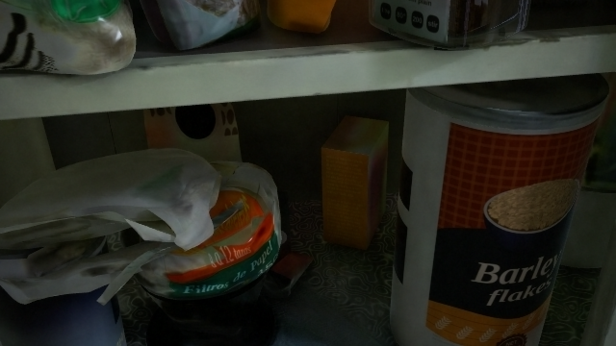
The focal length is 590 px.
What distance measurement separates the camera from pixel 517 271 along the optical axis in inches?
16.20

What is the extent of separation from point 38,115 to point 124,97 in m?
0.044

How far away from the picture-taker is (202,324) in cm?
49.3

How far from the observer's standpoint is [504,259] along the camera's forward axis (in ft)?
1.327

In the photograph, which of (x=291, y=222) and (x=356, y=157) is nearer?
(x=356, y=157)

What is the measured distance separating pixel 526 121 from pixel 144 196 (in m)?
0.250

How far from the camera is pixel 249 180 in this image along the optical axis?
0.468 meters

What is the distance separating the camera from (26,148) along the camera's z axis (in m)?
0.565

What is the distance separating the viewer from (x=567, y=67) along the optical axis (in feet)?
1.062

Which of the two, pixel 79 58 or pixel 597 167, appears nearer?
pixel 79 58

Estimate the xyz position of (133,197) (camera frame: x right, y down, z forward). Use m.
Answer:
(-0.119, 0.017, 0.405)

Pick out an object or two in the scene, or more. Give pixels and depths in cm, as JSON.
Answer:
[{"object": "orange box", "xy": [354, 205], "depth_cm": 60.3}, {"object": "white bag", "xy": [63, 209], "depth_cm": 40.1}]

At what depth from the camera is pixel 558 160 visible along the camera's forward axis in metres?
0.367

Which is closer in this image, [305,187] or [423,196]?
[423,196]

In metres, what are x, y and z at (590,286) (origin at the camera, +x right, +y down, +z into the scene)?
(0.271, 0.110, 0.571)

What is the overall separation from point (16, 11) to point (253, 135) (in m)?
0.391

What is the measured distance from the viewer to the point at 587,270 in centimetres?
59.2

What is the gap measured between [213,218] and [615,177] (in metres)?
0.362
